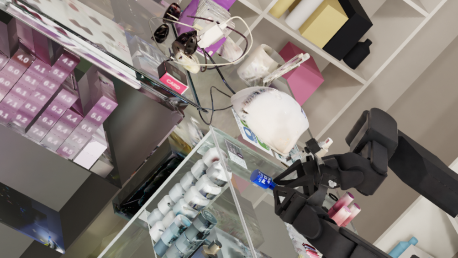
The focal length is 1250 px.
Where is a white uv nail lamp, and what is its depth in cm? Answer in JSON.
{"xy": [266, 120], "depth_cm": 313.1}
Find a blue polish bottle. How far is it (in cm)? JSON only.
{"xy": [261, 182], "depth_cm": 285.8}
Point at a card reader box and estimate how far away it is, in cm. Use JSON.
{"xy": [175, 81], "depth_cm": 297.0}
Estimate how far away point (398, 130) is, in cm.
317.9
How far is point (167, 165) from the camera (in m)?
3.06
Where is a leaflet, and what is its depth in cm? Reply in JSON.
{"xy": [254, 138], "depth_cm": 310.7}
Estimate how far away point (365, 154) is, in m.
2.98
